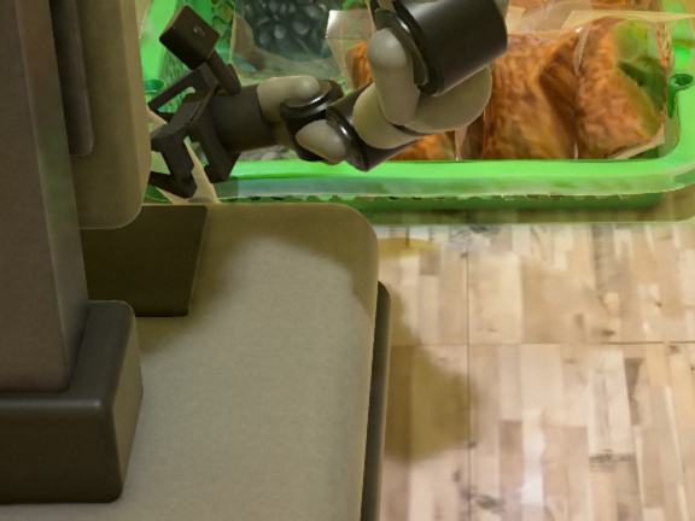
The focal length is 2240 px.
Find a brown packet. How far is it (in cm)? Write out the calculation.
Location: (634, 95)
Endpoints: (579, 69), (667, 94)
Apparent size = √((667 − 579)² + (94 − 69)²) = 91 px
Actual size ≈ 9.0 cm
Distance from the camera = focal length × actual size ÷ apparent size = 2240 × 9.0 ÷ 91 = 221.5 cm
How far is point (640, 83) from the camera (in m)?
2.151
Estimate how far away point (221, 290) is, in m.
1.734
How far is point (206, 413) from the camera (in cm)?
160.6
